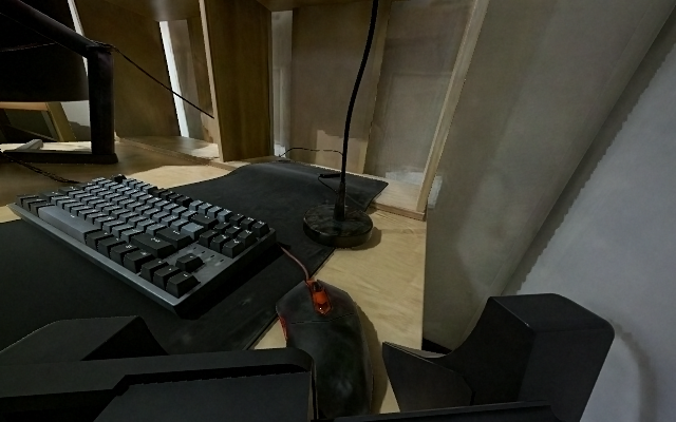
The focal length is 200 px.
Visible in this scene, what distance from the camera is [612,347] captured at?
13.32 inches

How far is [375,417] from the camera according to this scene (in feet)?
0.104

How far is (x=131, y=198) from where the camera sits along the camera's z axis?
299mm

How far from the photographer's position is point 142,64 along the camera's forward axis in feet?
2.730

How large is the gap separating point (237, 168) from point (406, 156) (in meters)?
0.542

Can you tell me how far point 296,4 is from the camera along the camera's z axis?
0.589 meters

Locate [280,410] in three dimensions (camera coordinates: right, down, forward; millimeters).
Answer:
(-8, 28, 28)

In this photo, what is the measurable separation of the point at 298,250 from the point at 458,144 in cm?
59.3

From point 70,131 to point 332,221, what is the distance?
1.779 metres

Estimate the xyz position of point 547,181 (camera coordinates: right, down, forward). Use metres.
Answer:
(0.583, -0.081, 0.557)

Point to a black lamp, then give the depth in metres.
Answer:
[334, 218], 0.337 metres

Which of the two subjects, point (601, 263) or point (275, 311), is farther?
point (601, 263)

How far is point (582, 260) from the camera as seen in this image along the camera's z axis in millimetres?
435

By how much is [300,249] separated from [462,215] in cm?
60.9

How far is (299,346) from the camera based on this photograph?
138 millimetres

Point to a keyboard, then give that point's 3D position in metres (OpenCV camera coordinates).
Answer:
(124, 217), at (-0.274, 0.009, 0.257)

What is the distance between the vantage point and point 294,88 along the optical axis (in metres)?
0.689

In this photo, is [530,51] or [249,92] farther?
[249,92]
